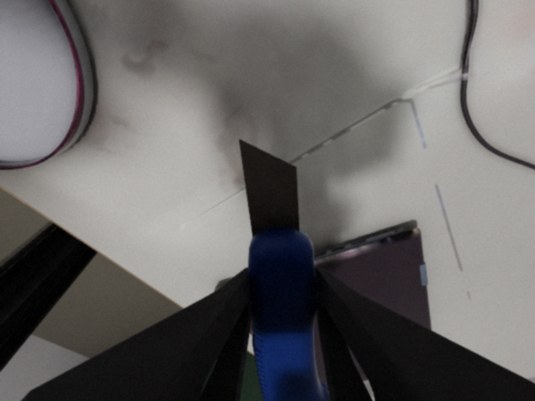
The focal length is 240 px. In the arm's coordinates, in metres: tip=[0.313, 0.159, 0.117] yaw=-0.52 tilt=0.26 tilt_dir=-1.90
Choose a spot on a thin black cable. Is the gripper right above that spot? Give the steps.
Thin black cable: at (475, 3)
Spot straight below the gripper: (275, 164)
Offset right in the picture ~ 0.127 m
Offset up in the picture ~ 0.110 m
Picture right, in the arm's axes = (cos(yaw), sin(yaw)) = (cos(-0.52), sin(-0.52)) = (0.868, -0.497)
Picture up, in the arm's axes = (-sin(yaw), cos(yaw)) = (0.497, 0.868)
Move = offset right * picture right + offset up * picture up = 0.127 * (0.868, -0.497) + 0.110 * (0.497, 0.868) = (0.165, 0.032) m
New position = tip + move = (0.313, 0.159) + (0.165, 0.032) = (0.478, 0.191) m
Distance to move = sqrt(0.165**2 + 0.032**2) = 0.168 m
Lined up (within 0.02 m)? 0.168 >= 0.02, so no
